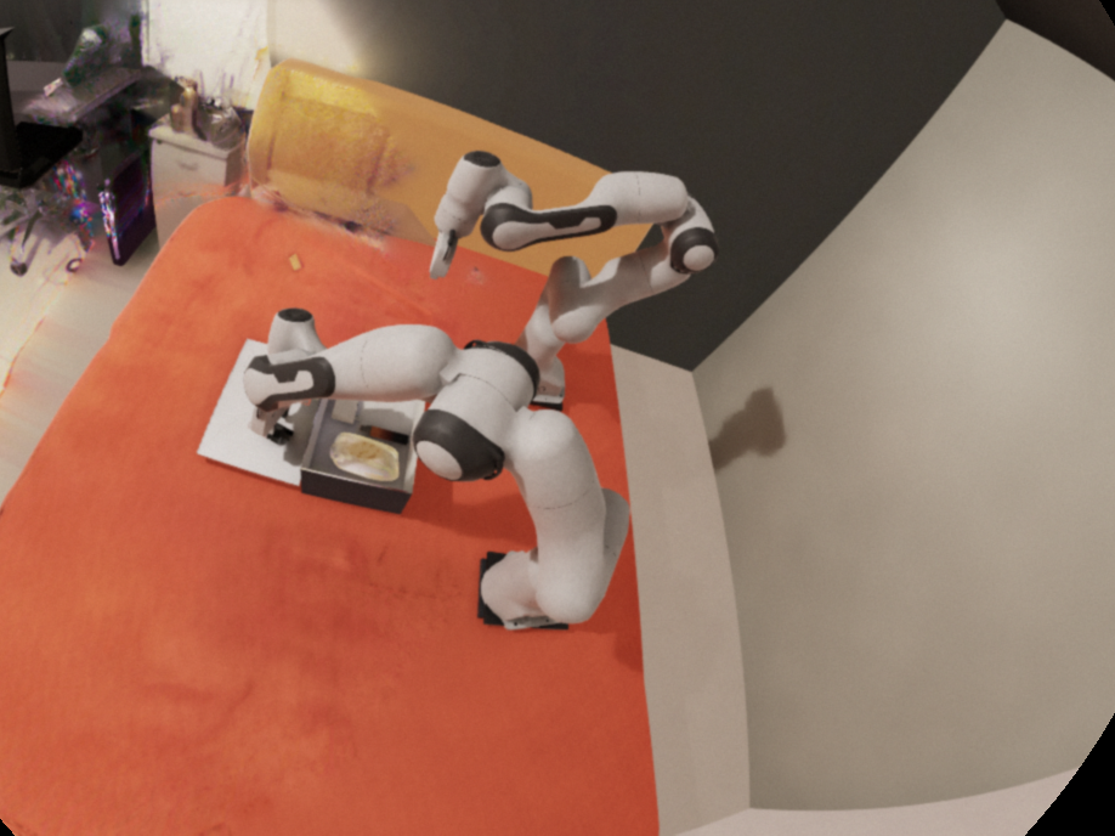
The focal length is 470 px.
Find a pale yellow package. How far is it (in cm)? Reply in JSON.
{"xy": [356, 453], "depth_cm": 99.9}
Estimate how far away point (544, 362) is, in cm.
125.6
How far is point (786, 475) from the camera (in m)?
1.767
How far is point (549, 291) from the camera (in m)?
1.134
